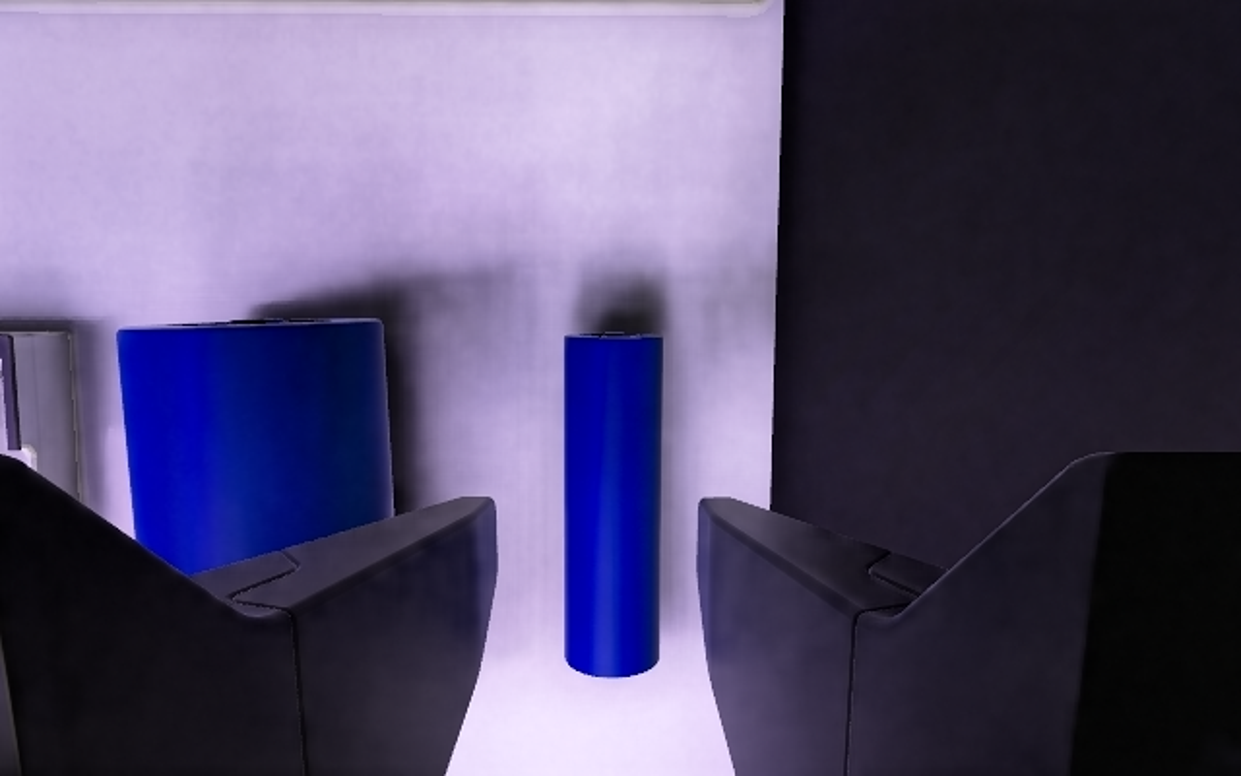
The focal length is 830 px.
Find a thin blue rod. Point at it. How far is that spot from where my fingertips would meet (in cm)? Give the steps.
Where the fingertips would meet: at (597, 543), depth ≈ 10.3 cm
Thin blue rod: at (617, 509), depth ≈ 11.7 cm
Ahead = object depth - fingertip depth = 11.7 - 10.3 = 1.4 cm
Right of the fingertips ≈ 0.2 cm
Down from the fingertips ≈ -0.2 cm
Distance = √(ahead² + right² + down²) = √(1.4² + 0.2² + (-0.2)²) = 1.4 cm
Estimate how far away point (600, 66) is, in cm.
12.4
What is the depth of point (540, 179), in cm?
12.6
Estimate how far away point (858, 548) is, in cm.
6.9
